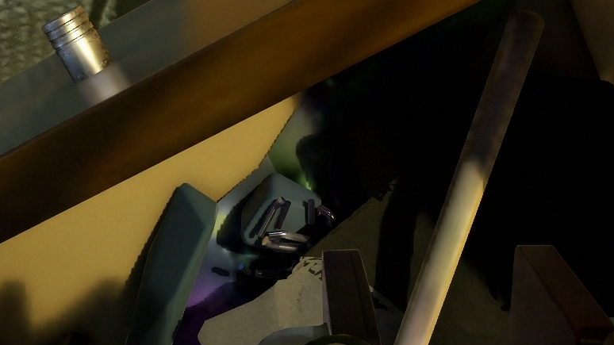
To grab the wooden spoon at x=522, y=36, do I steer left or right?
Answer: Right
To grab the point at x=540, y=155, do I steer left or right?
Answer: Right
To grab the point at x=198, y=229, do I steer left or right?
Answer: Left
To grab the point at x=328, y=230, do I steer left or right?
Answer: Left
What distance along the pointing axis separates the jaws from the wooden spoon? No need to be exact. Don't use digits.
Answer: Thirteen centimetres
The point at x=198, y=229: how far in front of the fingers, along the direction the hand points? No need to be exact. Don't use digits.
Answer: Seventeen centimetres
